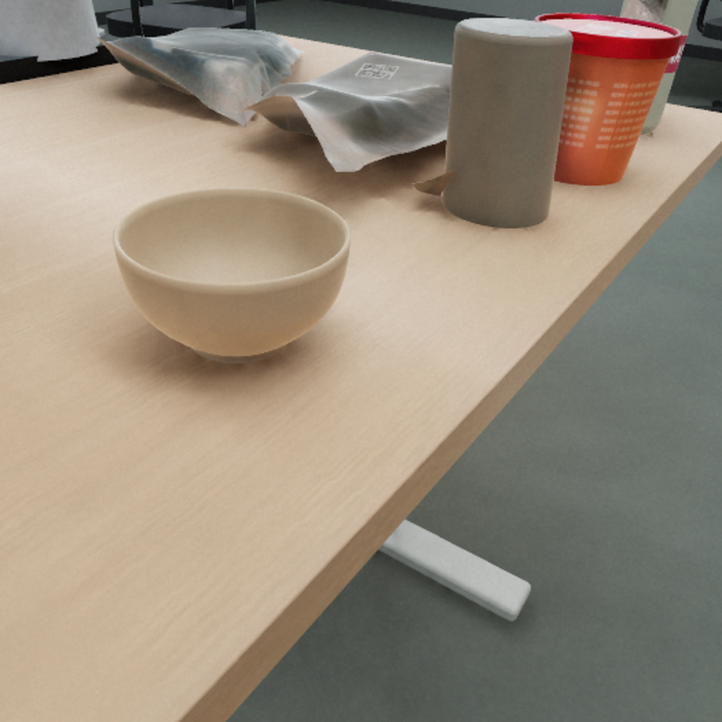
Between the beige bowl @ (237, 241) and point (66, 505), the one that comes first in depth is point (66, 505).
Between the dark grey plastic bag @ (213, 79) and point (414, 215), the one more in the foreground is point (414, 215).
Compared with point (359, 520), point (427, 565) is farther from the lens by 87.1 centimeters.
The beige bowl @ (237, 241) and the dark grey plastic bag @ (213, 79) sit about 33.7 centimeters from each other.
